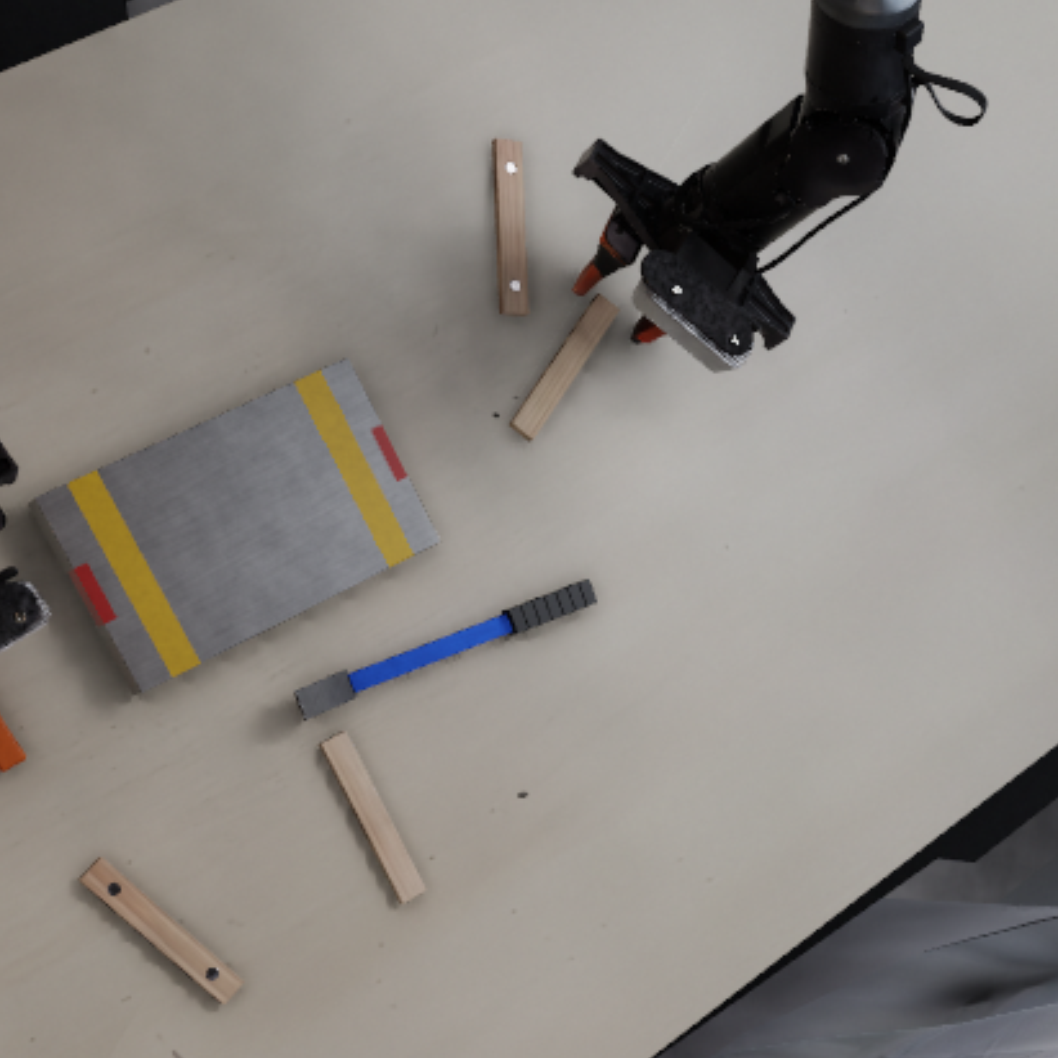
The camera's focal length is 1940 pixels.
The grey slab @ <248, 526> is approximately 12 cm in width.
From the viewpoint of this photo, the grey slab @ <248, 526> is 111 cm away.
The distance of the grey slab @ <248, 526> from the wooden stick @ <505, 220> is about 26 cm.
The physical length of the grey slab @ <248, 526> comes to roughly 20 cm.
